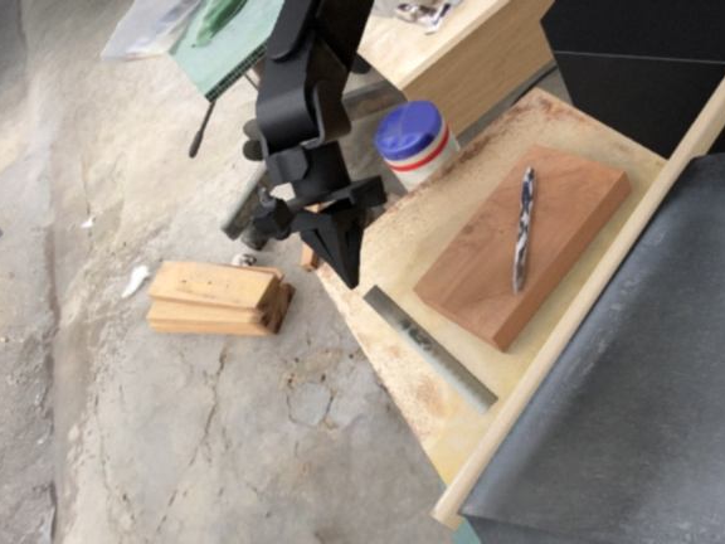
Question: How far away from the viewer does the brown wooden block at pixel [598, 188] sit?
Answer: 22.4 inches.

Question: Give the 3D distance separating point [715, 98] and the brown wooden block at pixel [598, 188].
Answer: 4.8 inches.

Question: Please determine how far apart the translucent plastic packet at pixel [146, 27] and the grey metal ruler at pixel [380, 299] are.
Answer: 39.2 inches.

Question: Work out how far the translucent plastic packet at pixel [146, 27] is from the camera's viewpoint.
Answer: 53.7 inches.

